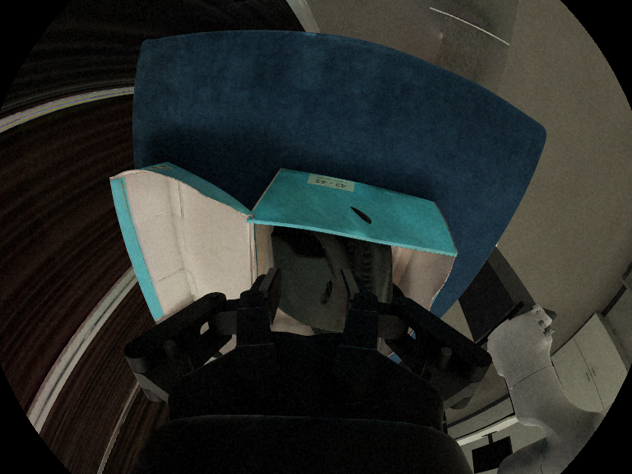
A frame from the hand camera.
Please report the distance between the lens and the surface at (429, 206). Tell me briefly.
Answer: About 25.0 cm from the camera.
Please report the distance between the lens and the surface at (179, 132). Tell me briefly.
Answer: About 25.5 cm from the camera.
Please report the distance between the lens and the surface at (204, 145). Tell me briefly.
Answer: About 26.4 cm from the camera.
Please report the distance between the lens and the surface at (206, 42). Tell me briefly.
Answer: About 18.9 cm from the camera.
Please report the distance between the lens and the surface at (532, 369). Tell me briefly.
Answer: About 26.1 cm from the camera.
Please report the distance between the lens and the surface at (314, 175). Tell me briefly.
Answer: About 26.5 cm from the camera.
